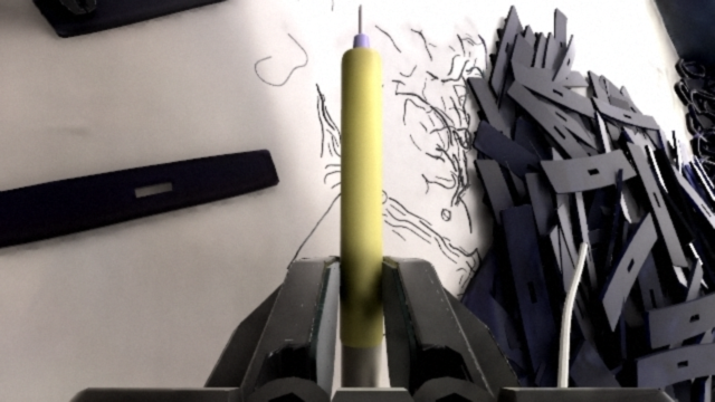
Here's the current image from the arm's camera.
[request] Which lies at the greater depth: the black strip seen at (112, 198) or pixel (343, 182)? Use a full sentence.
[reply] Checking the black strip seen at (112, 198) against pixel (343, 182), the farther from the camera turns out to be the black strip seen at (112, 198).
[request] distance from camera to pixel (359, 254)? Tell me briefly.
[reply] The depth at pixel (359, 254) is 91 millimeters.
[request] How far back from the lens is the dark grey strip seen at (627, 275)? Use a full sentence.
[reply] The camera sees the dark grey strip seen at (627, 275) at a depth of 202 millimeters.
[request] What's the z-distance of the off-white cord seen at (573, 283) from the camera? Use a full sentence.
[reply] The off-white cord seen at (573, 283) appears at a camera distance of 181 millimeters.
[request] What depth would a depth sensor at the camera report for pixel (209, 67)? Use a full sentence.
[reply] From where the picture was taken, pixel (209, 67) is about 150 millimeters away.
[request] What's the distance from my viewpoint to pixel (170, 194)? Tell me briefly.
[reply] The range from the camera to pixel (170, 194) is 128 millimeters.
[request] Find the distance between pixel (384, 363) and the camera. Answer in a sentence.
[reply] The distance from the camera to pixel (384, 363) comes out to 159 millimeters.
